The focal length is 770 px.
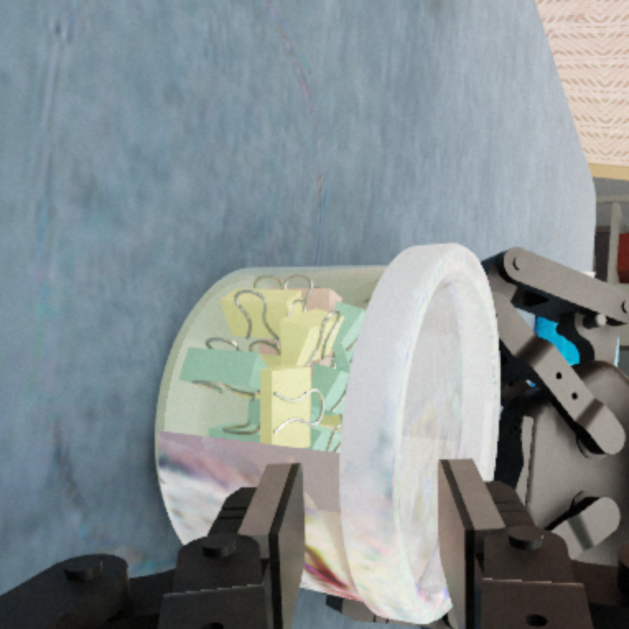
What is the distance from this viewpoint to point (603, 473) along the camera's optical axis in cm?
26.0

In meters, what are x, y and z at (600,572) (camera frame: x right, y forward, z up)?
(0.043, 0.112, -0.039)

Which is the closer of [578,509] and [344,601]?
[344,601]

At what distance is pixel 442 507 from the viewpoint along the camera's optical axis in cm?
15.1

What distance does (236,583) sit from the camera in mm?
105

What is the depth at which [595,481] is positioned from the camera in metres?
0.26

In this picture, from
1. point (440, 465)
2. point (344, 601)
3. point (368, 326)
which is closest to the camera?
point (440, 465)

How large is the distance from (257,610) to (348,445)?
8.0 centimetres

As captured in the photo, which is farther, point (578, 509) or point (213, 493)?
point (578, 509)

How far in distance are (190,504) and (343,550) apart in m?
0.04

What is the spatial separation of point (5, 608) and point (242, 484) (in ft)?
0.28

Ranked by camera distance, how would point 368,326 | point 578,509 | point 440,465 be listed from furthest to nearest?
point 578,509
point 368,326
point 440,465

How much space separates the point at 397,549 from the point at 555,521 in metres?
0.10

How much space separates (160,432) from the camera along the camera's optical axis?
19.4cm

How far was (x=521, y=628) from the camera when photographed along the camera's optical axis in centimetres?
8.1

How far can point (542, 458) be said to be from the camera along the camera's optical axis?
0.25 meters

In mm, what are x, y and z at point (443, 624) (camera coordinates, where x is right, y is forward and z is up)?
(40, 236, -97)

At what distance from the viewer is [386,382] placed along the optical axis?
0.17m

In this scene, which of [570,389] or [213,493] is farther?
[570,389]

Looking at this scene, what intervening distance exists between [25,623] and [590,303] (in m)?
0.22

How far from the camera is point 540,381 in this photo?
0.25 m

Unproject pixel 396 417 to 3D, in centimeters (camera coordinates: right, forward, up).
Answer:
(1.7, 16.3, -2.2)
